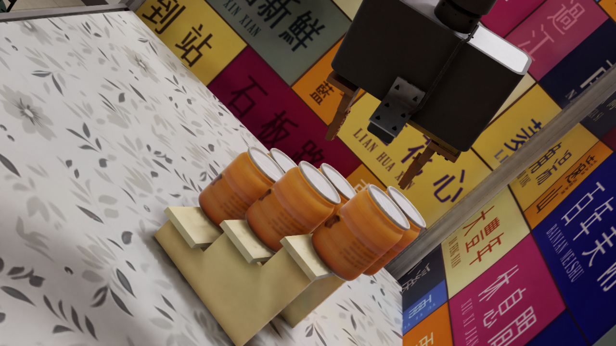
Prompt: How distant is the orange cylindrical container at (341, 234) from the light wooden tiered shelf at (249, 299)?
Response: Roughly 0.12 metres

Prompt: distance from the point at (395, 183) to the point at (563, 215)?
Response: Roughly 0.45 metres

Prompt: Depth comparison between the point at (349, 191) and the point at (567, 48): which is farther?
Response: The point at (567, 48)

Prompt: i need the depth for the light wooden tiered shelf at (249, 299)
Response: Roughly 0.88 metres

